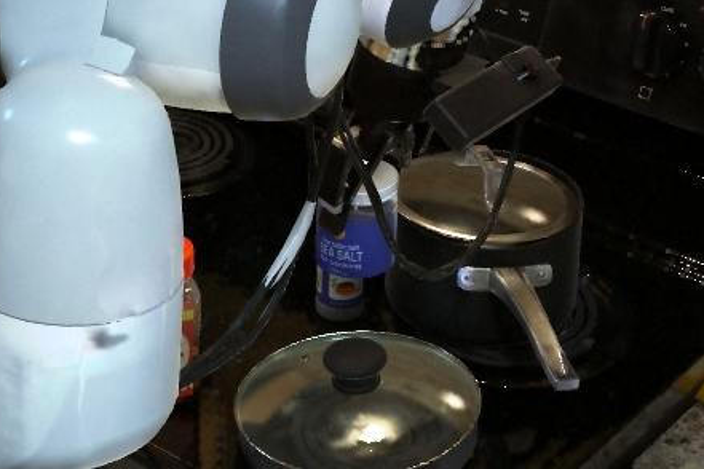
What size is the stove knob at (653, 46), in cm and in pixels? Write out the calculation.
Real size ≈ 6.2 cm
Endpoints: (653, 9), (653, 76)
Size in pixels = 76 - 9 = 67 px
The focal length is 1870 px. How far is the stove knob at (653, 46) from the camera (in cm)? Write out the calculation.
Distance = focal length × real size / size in pixels = 1870 × 6.2 / 67 = 173.0 cm
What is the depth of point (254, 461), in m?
1.539
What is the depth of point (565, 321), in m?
1.716
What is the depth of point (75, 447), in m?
0.926
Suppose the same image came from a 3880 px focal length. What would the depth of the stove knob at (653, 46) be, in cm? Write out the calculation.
Distance = focal length × real size / size in pixels = 3880 × 6.2 / 67 = 359.0 cm
